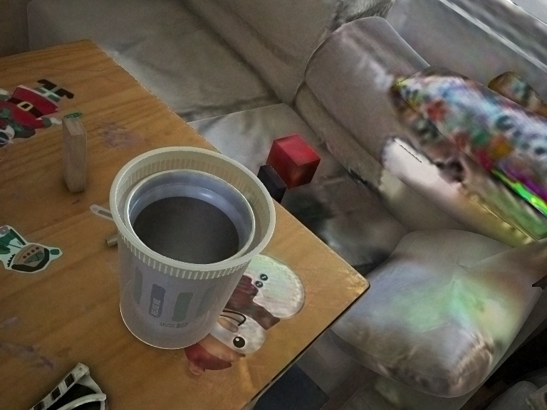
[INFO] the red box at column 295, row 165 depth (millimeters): 1436
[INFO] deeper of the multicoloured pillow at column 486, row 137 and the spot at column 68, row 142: multicoloured pillow at column 486, row 137
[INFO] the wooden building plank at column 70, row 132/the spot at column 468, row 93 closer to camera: wooden building plank at column 70, row 132
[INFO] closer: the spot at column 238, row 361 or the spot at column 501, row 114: spot at column 238, row 361
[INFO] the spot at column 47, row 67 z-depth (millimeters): 640
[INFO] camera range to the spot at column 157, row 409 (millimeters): 396
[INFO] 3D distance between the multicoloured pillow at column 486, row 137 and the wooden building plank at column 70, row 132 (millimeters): 1166
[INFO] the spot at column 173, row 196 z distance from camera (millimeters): 411
